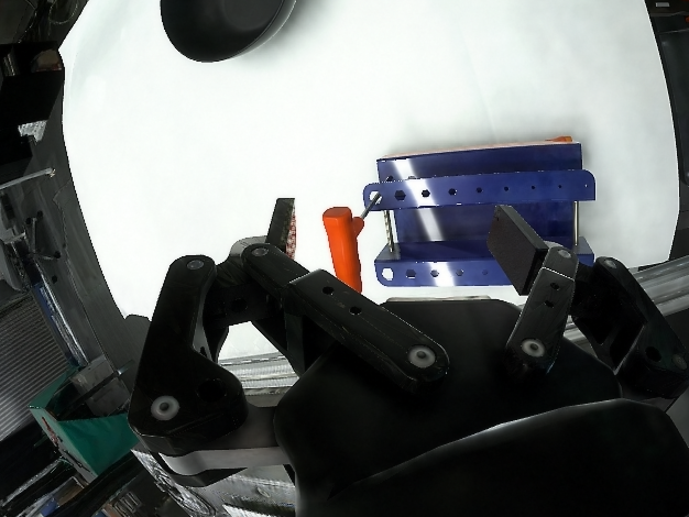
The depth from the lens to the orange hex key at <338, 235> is 24.8 centimeters.
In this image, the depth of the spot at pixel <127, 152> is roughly 51.4 centimeters.
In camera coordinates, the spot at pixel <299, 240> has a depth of 44.9 centimeters.
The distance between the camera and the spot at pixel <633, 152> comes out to 25.9 centimeters.
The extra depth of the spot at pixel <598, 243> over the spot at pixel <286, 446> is 25.1 centimeters.
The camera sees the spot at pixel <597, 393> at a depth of 6.7 centimeters.
